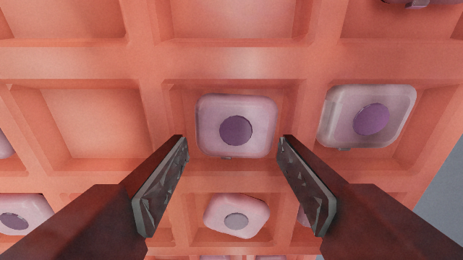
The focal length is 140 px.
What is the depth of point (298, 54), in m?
0.062
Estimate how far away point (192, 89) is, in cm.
7.9
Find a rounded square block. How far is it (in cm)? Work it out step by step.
Pixel: (217, 136)
Edges: (195, 124), (275, 129)
Size in pixels = √((275 - 195)² + (129 - 124)²) = 80 px
True size ≈ 4.4 cm
Depth = focal length · true size / size in pixels = 140 · 4.4 / 80 = 7.7 cm
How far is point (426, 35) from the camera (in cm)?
7.0
